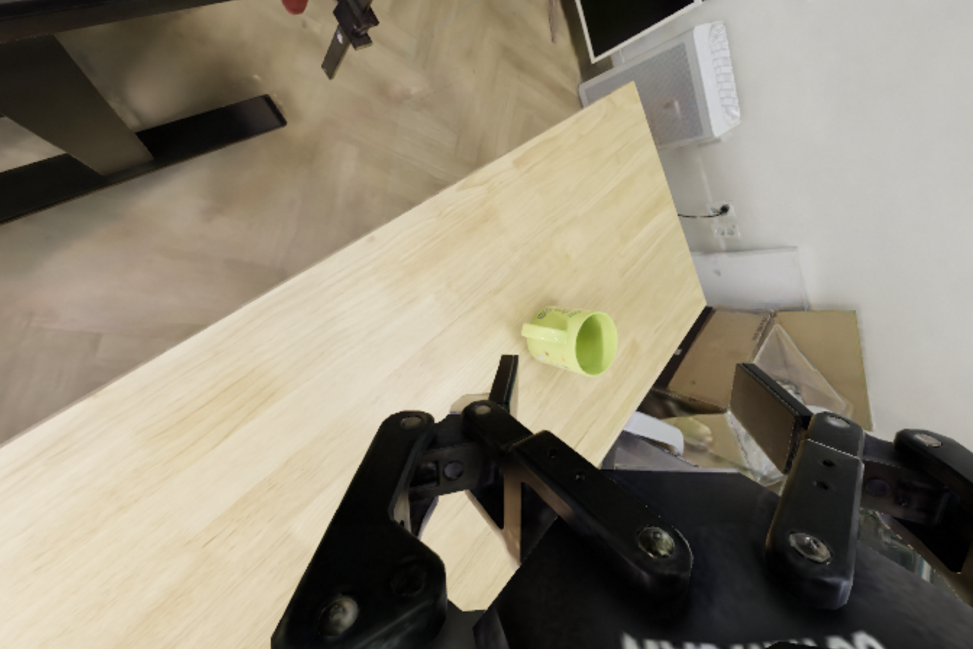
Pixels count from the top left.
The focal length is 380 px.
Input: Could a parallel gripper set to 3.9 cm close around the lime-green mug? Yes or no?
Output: no
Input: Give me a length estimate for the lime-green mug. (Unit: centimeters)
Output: Based on the photo, the length of the lime-green mug is estimated at 13.6 cm.
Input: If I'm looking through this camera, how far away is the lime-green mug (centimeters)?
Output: The distance from the camera to the lime-green mug is 54.0 cm.
